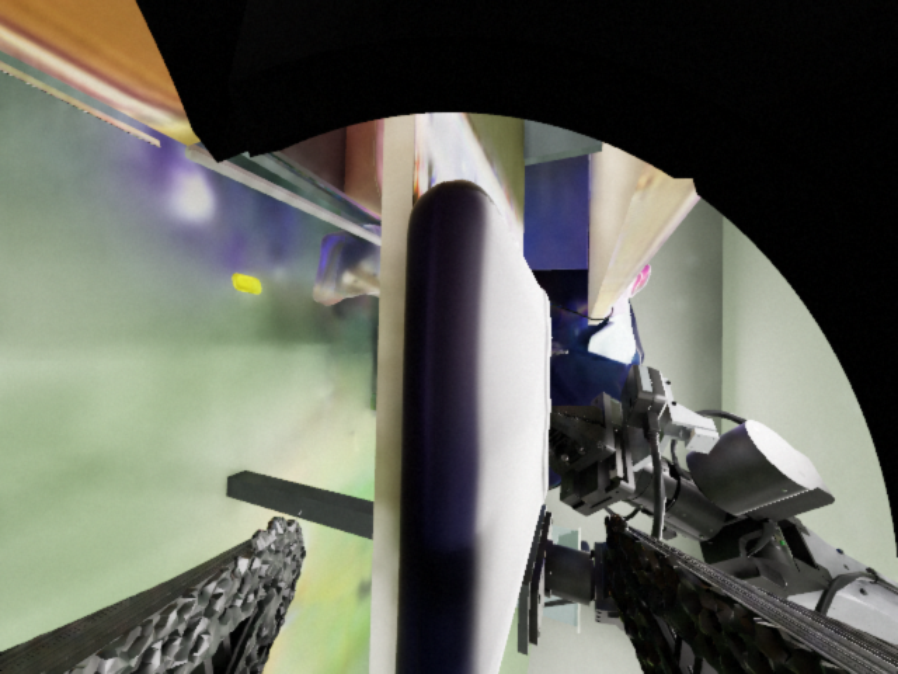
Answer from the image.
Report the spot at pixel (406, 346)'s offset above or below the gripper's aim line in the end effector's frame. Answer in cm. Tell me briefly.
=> It's 5.3 cm up in the gripper's frame.
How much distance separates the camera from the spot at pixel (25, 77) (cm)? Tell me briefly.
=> 9.5 cm.
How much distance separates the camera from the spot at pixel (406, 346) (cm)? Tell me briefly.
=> 9.5 cm.
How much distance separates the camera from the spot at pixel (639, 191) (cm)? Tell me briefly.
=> 10.5 cm.
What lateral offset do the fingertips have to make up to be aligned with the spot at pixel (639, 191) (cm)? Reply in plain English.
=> Roughly 6.1 cm to the right for the spot at pixel (639, 191).
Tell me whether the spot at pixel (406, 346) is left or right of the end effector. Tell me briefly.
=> It's left for the spot at pixel (406, 346).
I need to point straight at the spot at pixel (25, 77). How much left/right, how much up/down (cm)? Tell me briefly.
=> Slide 12.5 cm to the left and 13.1 cm up.
